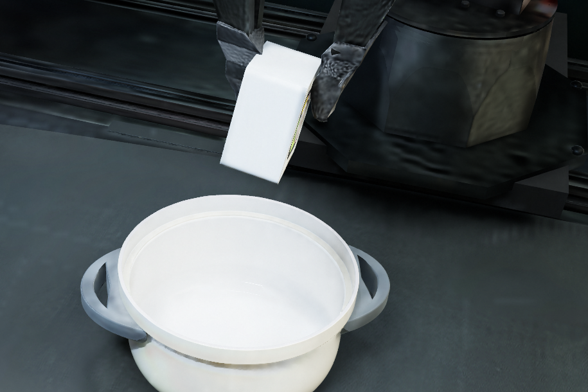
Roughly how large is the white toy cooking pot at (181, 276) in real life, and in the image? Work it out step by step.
Actual size ≈ 12.3 cm
Opposite edges: (142, 220), (326, 375)
Size in pixels = √((326 - 142)² + (375 - 220)²) = 241 px
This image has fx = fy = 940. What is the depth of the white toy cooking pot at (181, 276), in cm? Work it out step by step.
Depth = focal length × actual size / size in pixels = 940 × 12.3 / 241 = 48.0 cm
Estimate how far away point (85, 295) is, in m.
0.449
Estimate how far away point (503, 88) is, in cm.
57.5
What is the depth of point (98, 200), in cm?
59.0
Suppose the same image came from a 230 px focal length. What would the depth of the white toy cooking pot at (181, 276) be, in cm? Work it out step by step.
Depth = focal length × actual size / size in pixels = 230 × 12.3 / 241 = 11.7 cm
